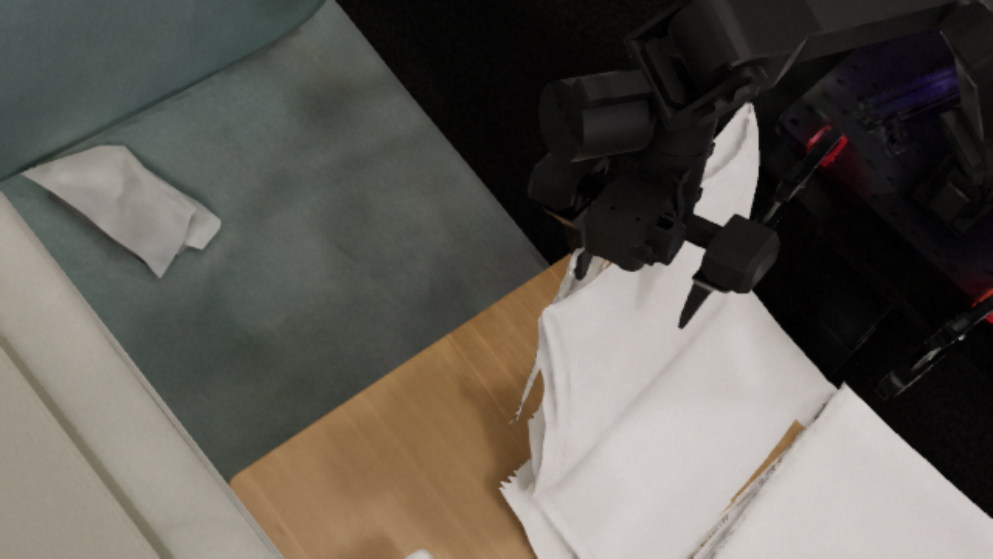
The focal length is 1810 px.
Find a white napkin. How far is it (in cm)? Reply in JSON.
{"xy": [140, 216], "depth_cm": 187.2}
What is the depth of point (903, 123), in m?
1.74
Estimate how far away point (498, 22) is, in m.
2.75
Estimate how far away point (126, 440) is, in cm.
114.2
